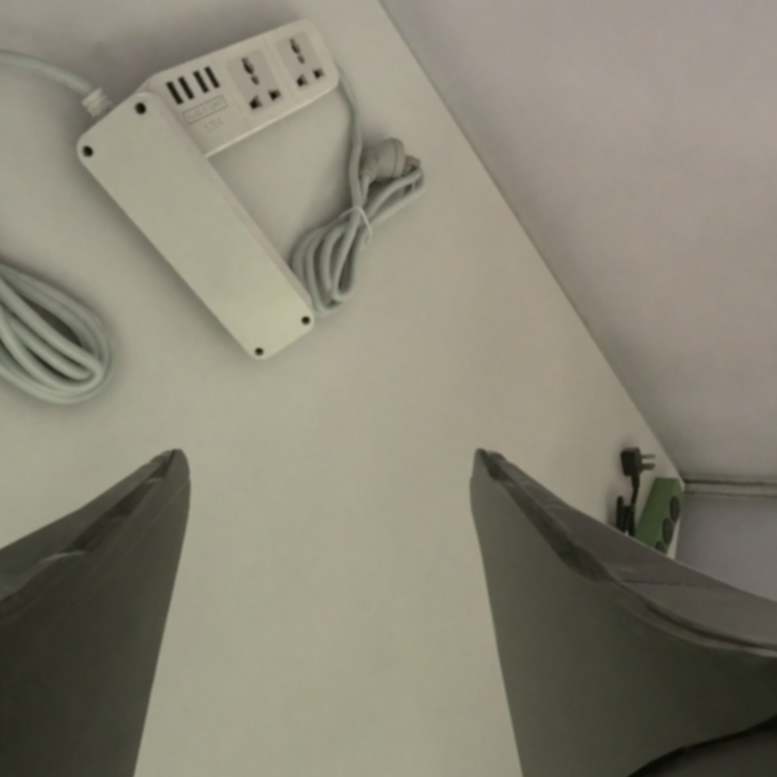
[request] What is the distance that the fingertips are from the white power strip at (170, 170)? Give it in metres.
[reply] 0.234
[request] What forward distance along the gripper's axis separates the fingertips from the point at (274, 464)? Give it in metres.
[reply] 0.139
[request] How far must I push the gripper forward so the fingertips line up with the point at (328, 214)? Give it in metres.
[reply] 0.316
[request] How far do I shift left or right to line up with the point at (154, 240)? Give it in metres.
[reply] 0.099 left
